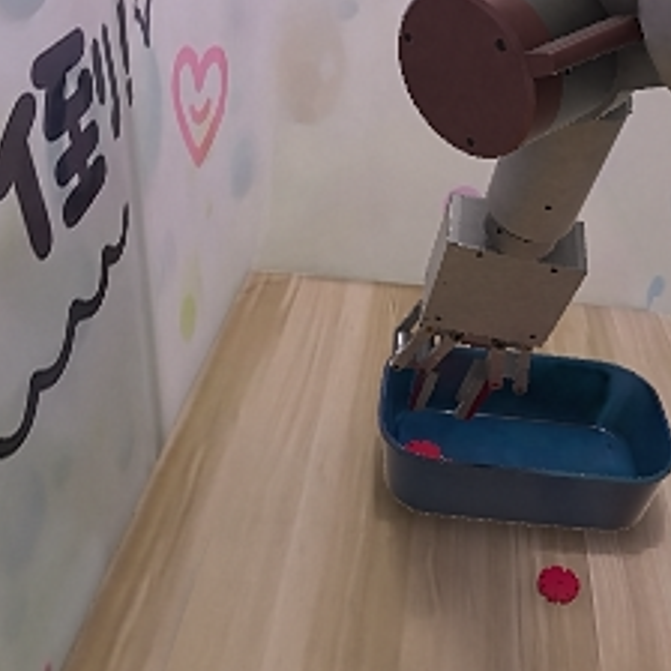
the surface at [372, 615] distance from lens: 50.0 cm
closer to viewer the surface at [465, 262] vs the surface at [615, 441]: the surface at [465, 262]
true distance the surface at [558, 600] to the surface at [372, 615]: 13.5 cm
